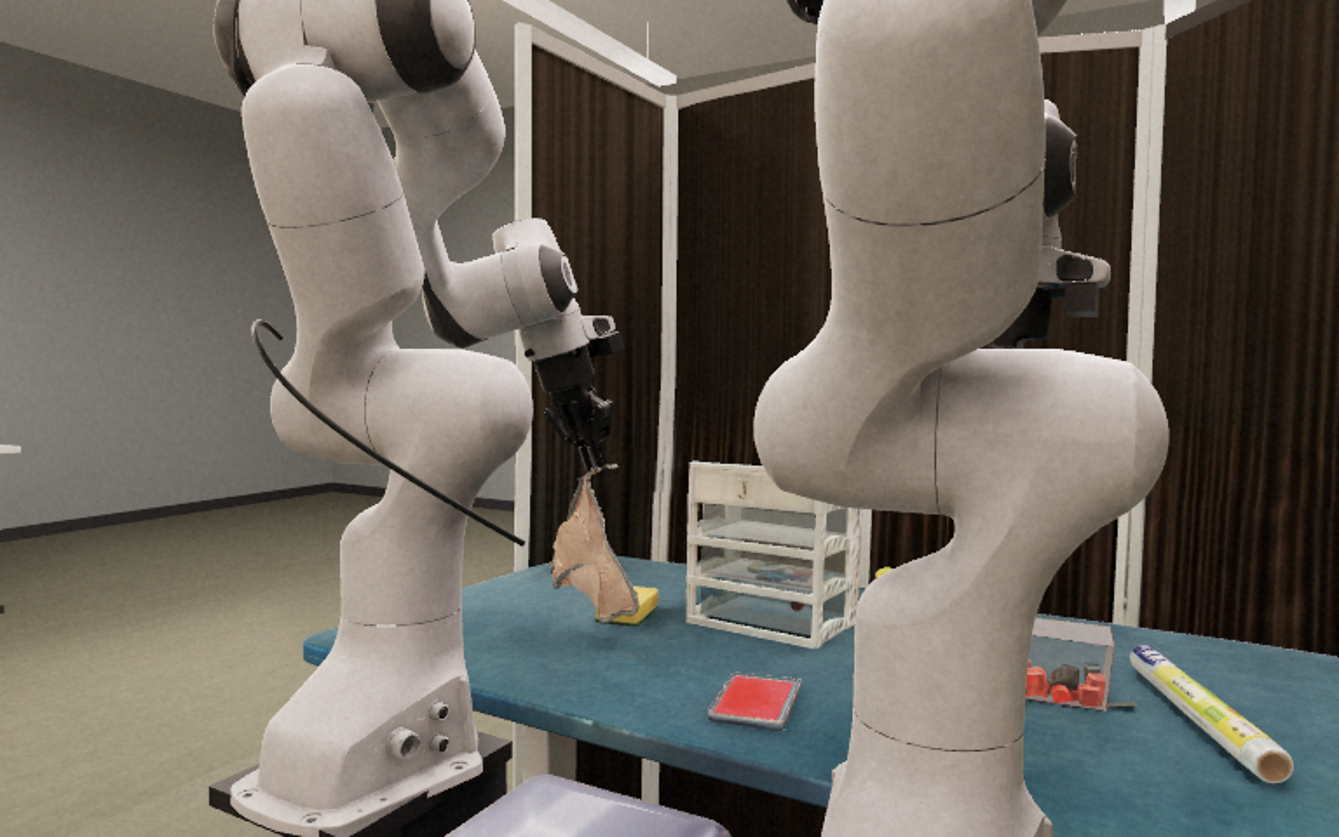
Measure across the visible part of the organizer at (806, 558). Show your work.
Real size ≈ 25.6 cm
Edges: (687, 552), (859, 558)
Size in pixels = sqrt((859 - 687)^2 + (558 - 552)^2) = 172 px
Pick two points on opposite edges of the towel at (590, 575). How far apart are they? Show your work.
Real size ≈ 17.5 cm
Edges: (570, 503), (604, 622)
Size in pixels = sqrt((604 - 570)^2 + (622 - 503)^2) = 124 px
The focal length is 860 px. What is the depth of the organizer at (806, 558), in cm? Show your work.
Distance from the camera = focal length * real size / size in pixels = 860 * 25.6 / 172 = 128.0 cm
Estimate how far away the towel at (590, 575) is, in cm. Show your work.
Distance from the camera = focal length * real size / size in pixels = 860 * 17.5 / 124 = 121.4 cm
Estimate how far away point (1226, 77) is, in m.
1.432
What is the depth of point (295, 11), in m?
0.667
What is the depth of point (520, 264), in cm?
102.0
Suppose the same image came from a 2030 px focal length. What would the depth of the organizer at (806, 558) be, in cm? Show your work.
Distance from the camera = focal length * real size / size in pixels = 2030 * 25.6 / 172 = 302.1 cm
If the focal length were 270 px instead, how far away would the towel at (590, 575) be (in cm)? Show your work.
Distance from the camera = focal length * real size / size in pixels = 270 * 17.5 / 124 = 38.1 cm
